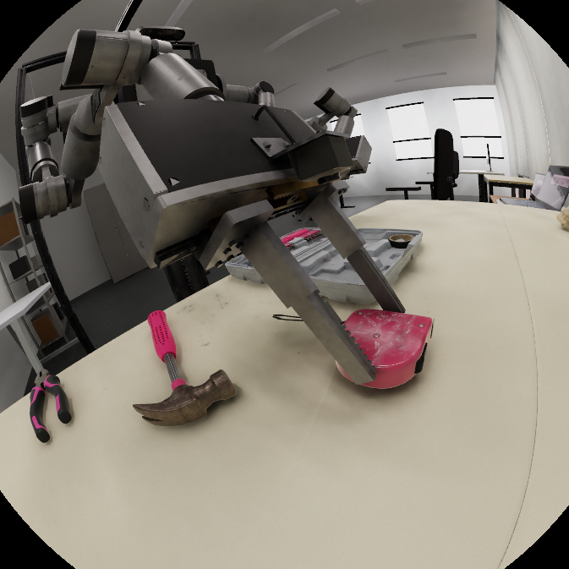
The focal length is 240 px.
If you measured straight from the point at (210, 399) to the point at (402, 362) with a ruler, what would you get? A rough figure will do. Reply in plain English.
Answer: I get 12 cm.
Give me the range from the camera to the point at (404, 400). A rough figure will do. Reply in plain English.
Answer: It's roughly 12 cm from the lens.
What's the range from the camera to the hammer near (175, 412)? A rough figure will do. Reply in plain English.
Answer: I'd say 13 cm.
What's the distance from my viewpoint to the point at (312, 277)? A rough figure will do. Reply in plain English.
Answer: About 25 cm.
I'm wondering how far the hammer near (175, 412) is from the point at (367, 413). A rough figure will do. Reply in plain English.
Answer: Best guess: 11 cm.
